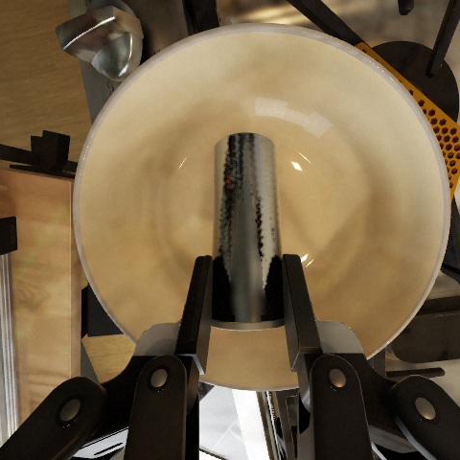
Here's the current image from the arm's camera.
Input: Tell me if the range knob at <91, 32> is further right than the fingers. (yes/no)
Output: no
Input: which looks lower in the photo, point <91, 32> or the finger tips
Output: the finger tips
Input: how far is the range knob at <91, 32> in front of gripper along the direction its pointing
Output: approx. 13.8 cm
